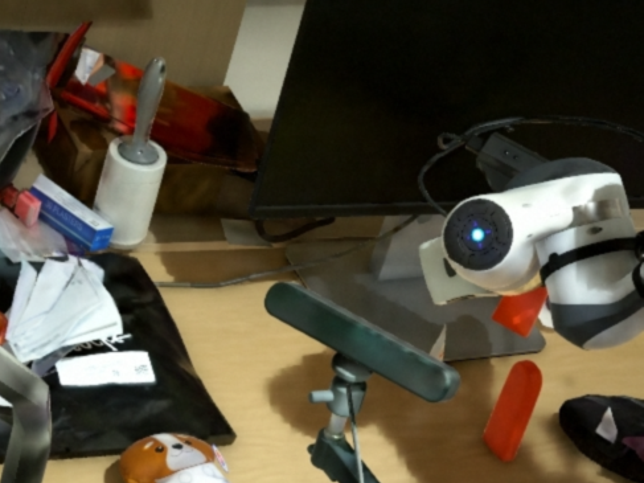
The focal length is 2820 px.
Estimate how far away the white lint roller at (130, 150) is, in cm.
305.9
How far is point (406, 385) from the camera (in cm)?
228.5
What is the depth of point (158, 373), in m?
2.936
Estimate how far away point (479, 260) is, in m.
2.658
